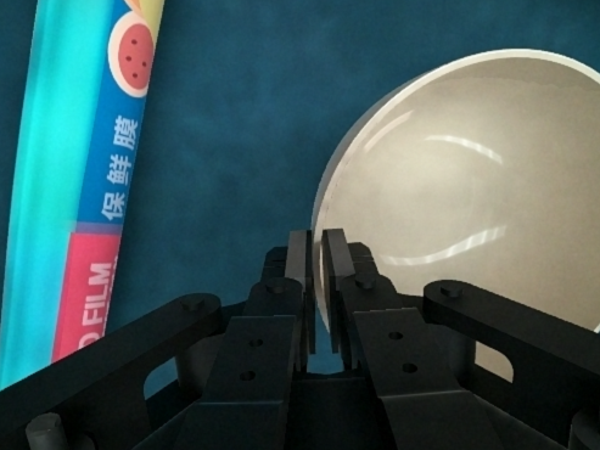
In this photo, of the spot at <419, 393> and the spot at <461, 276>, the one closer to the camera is the spot at <419, 393>.
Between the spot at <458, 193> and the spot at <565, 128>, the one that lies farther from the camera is the spot at <458, 193>.
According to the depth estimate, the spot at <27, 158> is 20 centimeters from the camera.
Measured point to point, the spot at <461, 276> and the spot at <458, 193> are 4 centimeters apart.
